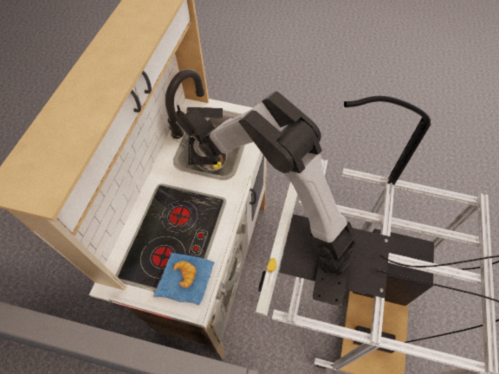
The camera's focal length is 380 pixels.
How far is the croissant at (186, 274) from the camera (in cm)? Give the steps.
Actual size ≈ 5.9 cm
Edge pixels: (181, 261), (190, 284)
Size in the image = sqrt((190 - 181)^2 + (284 - 261)^2) = 25 px
Depth = focal length * actual size / size in the image = 380 * 5.9 / 25 = 89.7 cm
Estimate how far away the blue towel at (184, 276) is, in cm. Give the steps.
Actual size ≈ 10.9 cm
Edge pixels: (177, 301), (191, 255)
Size in the image = sqrt((191 - 177)^2 + (301 - 255)^2) = 48 px
Depth = focal length * actual size / size in the image = 380 * 10.9 / 48 = 86.3 cm
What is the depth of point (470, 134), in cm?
200.3
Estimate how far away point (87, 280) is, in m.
1.547
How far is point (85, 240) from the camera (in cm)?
81.7
